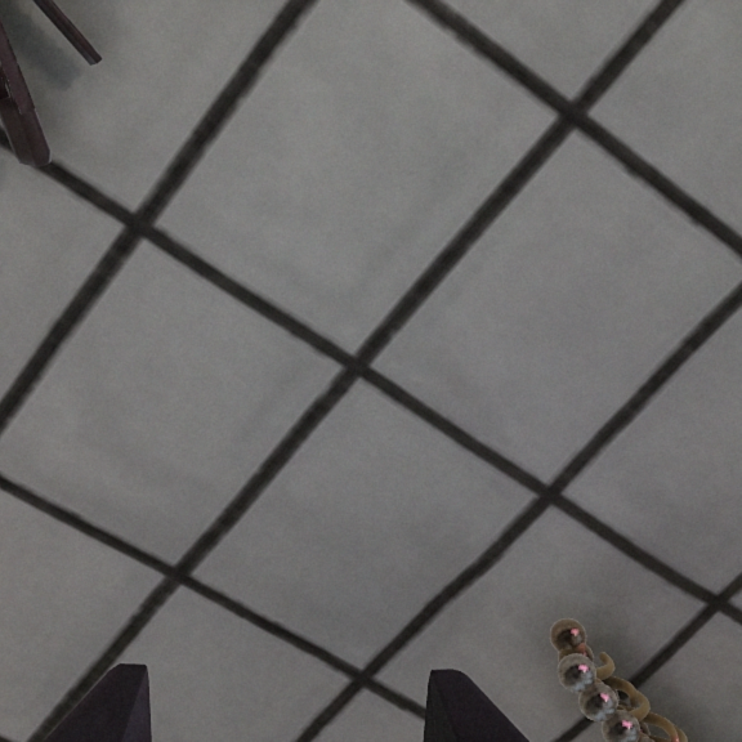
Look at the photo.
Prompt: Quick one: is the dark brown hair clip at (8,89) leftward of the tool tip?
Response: Yes

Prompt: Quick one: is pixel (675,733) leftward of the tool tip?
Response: No

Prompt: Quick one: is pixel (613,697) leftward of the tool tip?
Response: No

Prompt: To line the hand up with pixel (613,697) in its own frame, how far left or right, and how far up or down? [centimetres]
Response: Right: 5.0 centimetres and down: 4.5 centimetres

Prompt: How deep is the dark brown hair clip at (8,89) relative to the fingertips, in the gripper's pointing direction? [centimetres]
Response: About 6.1 centimetres

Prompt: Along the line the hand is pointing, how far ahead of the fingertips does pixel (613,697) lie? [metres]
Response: About 0.056 metres

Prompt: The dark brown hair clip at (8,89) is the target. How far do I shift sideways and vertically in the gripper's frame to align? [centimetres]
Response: Left: 3.5 centimetres and up: 4.5 centimetres

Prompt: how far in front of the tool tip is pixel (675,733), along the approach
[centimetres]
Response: About 6.0 centimetres

